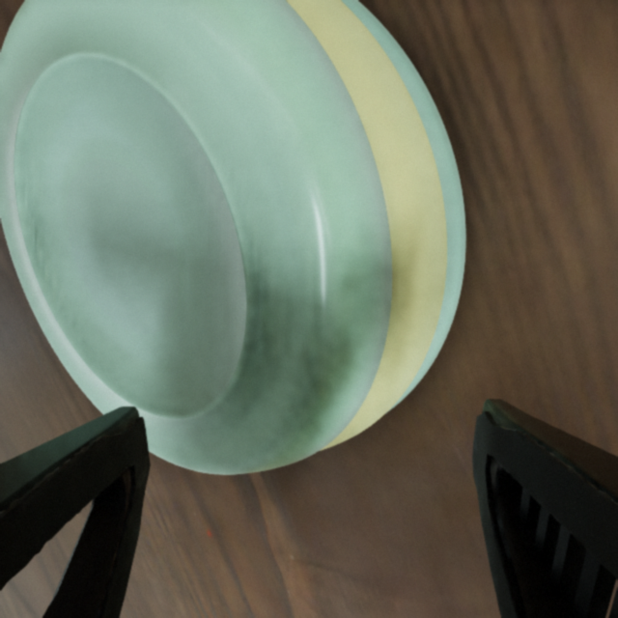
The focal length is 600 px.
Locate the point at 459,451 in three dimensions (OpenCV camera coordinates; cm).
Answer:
(5.3, 5.1, 21.4)

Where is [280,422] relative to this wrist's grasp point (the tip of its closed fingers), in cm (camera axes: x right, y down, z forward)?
(-0.9, 1.0, 5.9)

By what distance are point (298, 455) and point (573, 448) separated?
123mm

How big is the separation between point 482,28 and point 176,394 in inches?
5.78

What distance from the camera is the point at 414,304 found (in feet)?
0.563

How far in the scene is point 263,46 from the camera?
5.76 inches

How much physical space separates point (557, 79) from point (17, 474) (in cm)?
15.3

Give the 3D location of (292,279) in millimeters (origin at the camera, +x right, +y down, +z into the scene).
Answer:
(-4, -8, 156)

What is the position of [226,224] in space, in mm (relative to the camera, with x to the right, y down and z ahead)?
(-23, -23, 165)

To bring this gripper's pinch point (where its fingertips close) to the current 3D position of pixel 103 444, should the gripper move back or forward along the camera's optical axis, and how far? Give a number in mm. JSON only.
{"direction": "back", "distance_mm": 26}

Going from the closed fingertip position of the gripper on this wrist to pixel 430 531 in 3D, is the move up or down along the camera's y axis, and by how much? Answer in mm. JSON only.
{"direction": "down", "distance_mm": 63}

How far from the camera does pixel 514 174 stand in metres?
0.170

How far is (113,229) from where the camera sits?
0.199m

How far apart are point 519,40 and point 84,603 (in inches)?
6.31

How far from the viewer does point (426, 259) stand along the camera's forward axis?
168 millimetres

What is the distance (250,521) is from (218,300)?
149 mm

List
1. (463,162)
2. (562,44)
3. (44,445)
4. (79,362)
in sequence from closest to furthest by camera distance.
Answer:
(44,445) < (562,44) < (463,162) < (79,362)

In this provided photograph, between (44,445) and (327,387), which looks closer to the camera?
(44,445)

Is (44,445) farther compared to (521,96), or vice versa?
(521,96)

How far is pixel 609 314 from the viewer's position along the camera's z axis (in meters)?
0.172

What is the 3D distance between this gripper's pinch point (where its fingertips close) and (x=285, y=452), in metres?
0.073

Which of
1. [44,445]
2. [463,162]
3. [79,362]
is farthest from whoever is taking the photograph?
[79,362]

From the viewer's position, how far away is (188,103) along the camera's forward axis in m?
0.158

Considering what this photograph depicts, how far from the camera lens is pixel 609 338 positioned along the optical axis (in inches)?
6.89

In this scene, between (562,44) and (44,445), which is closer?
(44,445)

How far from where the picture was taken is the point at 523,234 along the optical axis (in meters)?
0.175

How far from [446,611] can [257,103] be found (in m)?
0.212
